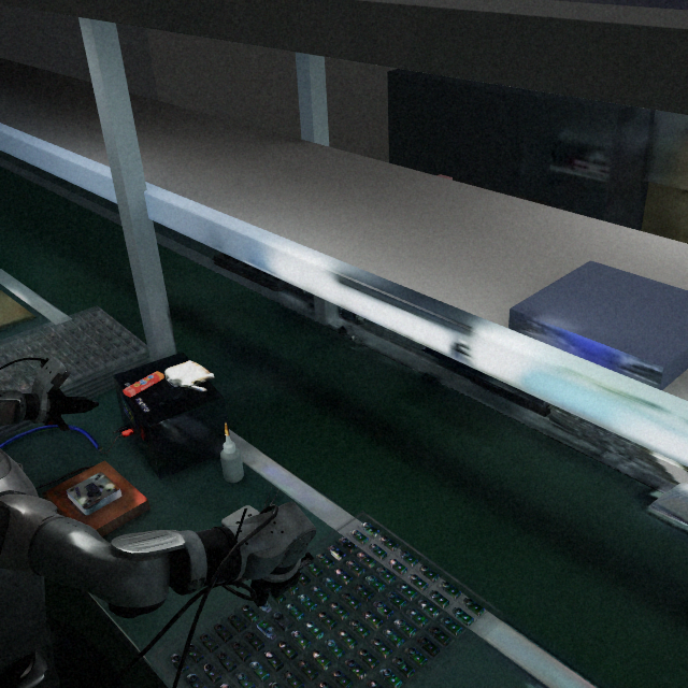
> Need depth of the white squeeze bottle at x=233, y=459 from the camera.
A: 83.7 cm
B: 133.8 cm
B
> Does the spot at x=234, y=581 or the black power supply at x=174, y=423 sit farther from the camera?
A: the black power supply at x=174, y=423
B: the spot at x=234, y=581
A
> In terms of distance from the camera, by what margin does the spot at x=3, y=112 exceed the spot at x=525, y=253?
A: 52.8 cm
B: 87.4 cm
B
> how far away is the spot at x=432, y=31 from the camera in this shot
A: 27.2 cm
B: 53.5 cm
B
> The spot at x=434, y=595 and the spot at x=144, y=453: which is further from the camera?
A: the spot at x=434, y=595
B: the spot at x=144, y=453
B
